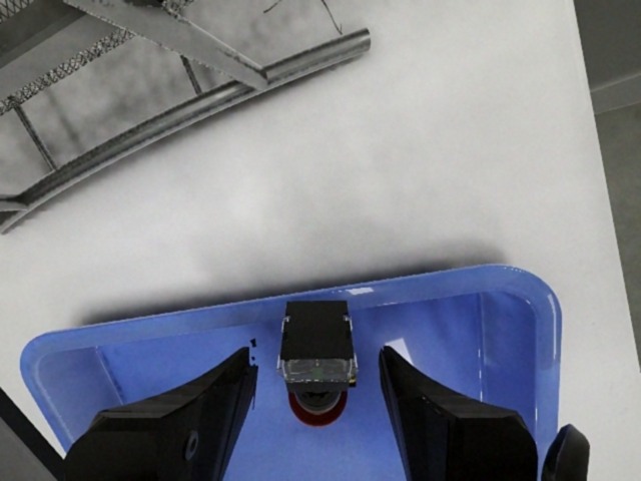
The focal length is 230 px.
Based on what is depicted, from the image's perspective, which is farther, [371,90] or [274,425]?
[274,425]

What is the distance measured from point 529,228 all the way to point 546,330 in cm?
5.6

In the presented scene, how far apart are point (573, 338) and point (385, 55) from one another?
20.8cm

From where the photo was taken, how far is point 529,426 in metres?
0.13

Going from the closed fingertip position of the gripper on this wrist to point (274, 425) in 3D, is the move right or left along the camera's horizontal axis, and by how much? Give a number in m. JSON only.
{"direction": "left", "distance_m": 0.034}

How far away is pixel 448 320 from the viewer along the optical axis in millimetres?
150

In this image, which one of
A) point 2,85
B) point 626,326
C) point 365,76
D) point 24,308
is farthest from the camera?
point 24,308

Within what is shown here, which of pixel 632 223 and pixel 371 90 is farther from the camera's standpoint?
pixel 632 223

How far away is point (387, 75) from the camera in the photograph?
0.403ft

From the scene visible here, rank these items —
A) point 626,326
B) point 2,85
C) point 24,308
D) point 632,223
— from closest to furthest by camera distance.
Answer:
point 2,85, point 626,326, point 24,308, point 632,223

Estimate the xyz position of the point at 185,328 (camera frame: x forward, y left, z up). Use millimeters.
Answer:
(131, 76, -49)

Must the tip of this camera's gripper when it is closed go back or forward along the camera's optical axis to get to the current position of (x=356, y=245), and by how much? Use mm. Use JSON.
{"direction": "forward", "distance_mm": 23}

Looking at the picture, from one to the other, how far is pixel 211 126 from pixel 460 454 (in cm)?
17.1

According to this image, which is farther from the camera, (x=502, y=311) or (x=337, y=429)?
(x=337, y=429)

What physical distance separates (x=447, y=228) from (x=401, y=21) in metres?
0.11

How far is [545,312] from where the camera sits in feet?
0.37

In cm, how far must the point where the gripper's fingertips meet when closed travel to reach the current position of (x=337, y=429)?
9.9

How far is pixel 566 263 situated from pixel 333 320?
0.485ft

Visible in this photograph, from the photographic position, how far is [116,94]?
5.31 inches

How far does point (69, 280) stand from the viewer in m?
0.17

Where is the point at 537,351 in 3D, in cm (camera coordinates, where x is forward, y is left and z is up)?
(11.9, -11.1, -5.7)

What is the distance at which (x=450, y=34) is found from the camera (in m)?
0.12

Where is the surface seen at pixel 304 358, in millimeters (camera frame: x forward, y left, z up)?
(93, 6, -47)

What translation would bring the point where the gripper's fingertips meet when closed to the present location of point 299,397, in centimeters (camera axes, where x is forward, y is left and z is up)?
(0.4, 1.0, -2.0)

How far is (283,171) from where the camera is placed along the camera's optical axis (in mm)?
139

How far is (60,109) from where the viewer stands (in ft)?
0.46

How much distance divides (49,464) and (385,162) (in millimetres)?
423
